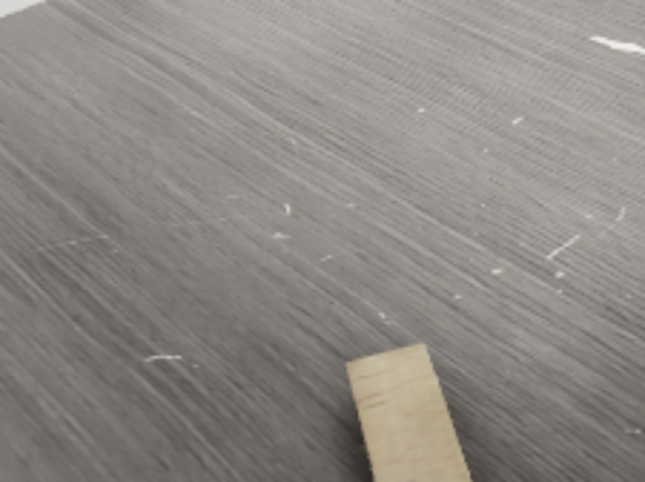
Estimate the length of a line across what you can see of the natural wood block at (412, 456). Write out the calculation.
Real size ≈ 2.4 cm
Endpoints: (373, 467), (458, 445)
Size in the image = sqrt((458 - 373)^2 + (467 - 445)^2) = 88 px
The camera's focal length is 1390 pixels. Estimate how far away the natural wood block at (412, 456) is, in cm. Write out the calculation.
Distance from the camera = focal length * real size / size in the image = 1390 * 2.4 / 88 = 37.9 cm
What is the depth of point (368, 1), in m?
0.66
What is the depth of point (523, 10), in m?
0.63
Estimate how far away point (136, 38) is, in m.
0.66
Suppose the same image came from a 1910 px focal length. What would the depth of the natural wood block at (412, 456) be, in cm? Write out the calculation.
Distance from the camera = focal length * real size / size in the image = 1910 * 2.4 / 88 = 52.1 cm
